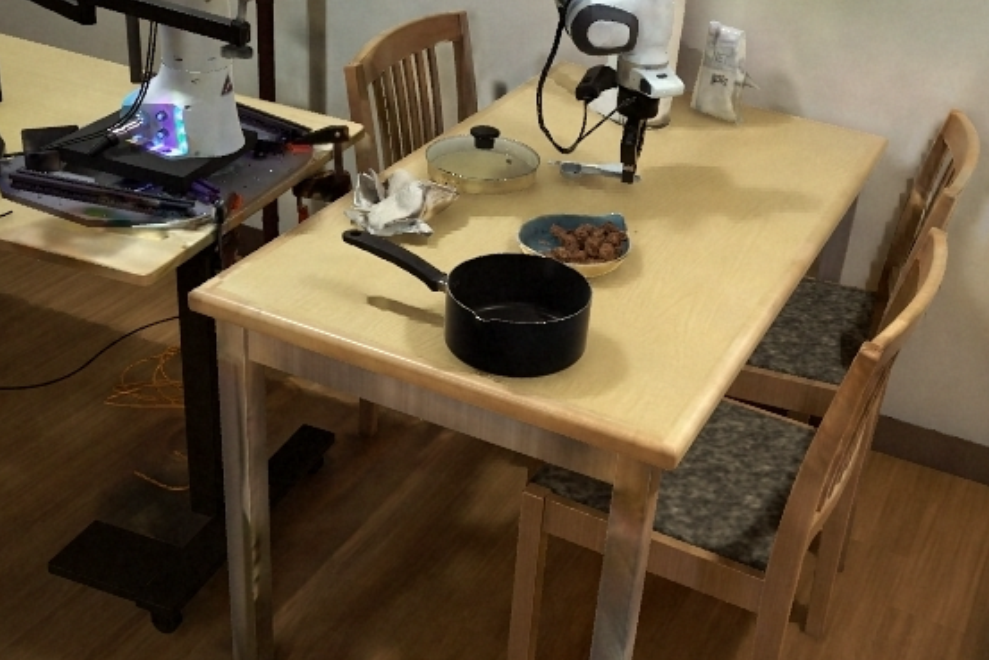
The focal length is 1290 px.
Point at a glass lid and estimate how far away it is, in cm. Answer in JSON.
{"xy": [469, 158], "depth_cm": 226.3}
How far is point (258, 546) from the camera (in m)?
2.101
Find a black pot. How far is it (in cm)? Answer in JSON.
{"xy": [528, 303], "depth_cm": 190.2}
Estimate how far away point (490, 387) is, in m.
1.723
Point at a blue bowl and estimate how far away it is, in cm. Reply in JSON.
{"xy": [539, 233], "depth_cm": 210.6}
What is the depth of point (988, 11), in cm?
253.2
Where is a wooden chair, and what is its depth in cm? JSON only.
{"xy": [780, 485], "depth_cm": 215.2}
